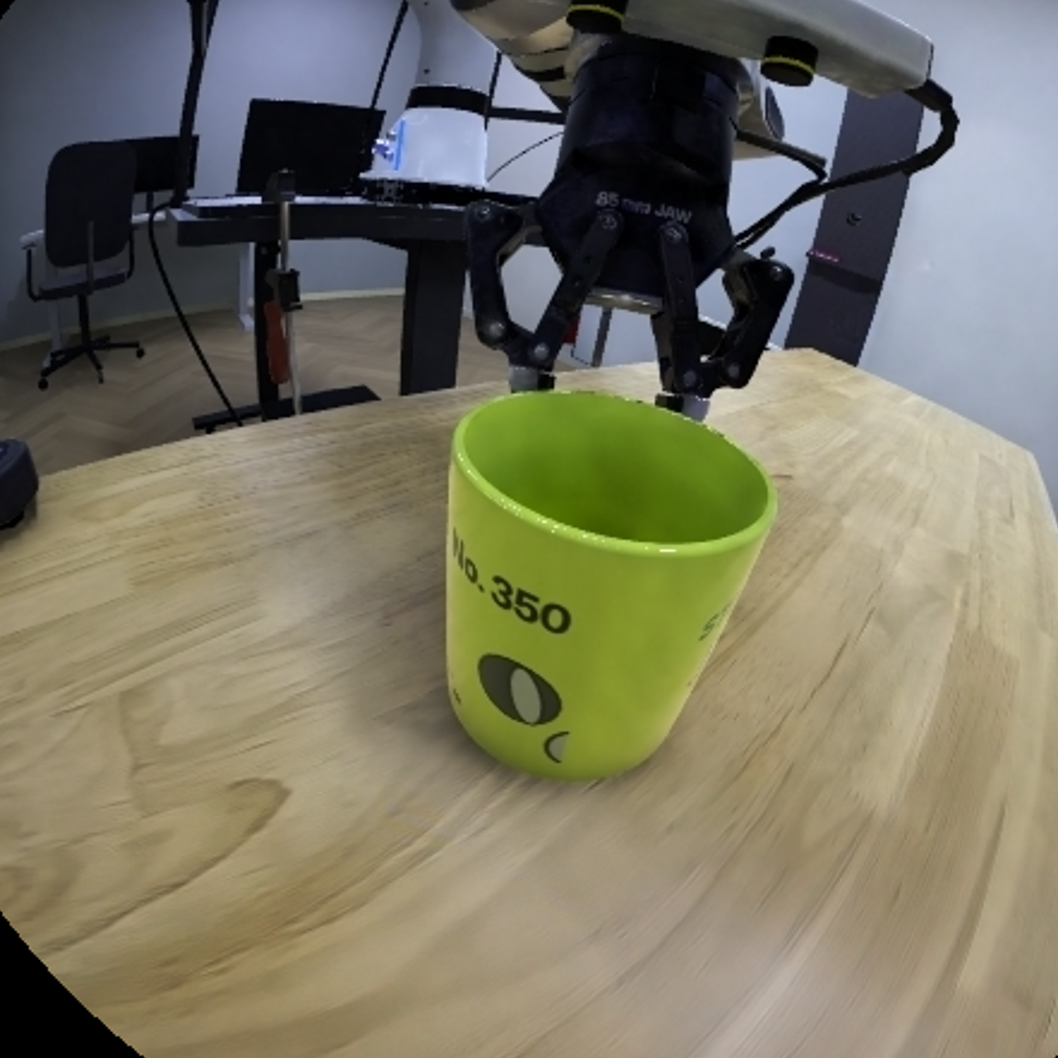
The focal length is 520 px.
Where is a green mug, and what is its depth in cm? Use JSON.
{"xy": [572, 485], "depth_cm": 18.0}
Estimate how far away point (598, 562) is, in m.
0.096
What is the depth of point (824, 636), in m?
0.220
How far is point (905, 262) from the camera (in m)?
1.556
